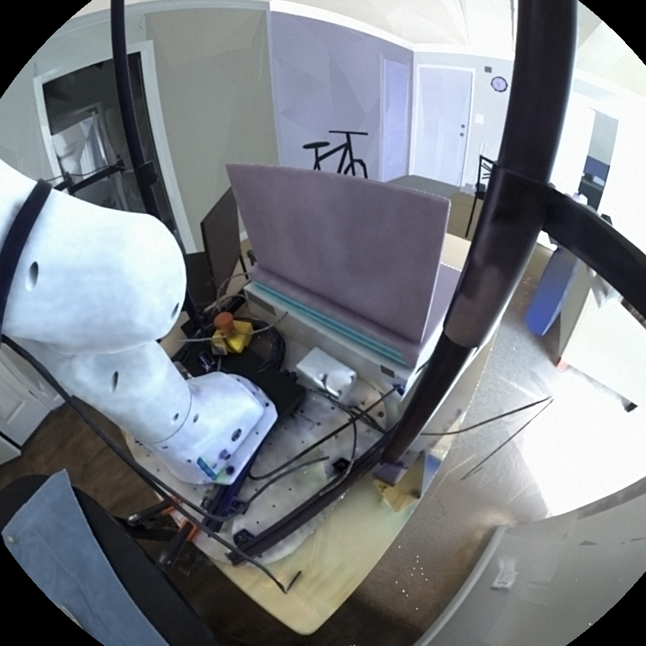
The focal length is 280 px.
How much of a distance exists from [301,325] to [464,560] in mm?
1170

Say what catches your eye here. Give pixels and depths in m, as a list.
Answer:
- open hinged box [378,273]: 0.381 m

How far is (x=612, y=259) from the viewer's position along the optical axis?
0.067 meters

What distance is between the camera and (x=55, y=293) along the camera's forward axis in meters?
0.108

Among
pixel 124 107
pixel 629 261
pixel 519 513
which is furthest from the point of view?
pixel 519 513

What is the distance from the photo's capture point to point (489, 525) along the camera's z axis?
816 mm

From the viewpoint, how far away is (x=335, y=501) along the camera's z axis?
1.217 ft

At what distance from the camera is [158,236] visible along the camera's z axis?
0.526 ft

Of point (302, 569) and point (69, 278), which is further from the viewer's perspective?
point (302, 569)

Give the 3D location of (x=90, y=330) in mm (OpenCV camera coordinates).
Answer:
(-152, 6, 135)

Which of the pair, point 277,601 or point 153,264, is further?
point 277,601

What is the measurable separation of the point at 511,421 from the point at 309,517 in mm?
1330

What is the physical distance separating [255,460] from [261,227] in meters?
0.423

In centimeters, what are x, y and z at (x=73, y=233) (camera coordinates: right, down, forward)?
(-15.2, -5.3, 11.2)

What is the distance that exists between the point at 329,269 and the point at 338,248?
5.7 centimetres

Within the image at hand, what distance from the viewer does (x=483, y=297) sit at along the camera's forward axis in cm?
13.3

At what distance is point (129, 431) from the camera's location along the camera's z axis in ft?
0.817

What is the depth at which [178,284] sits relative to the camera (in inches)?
7.07
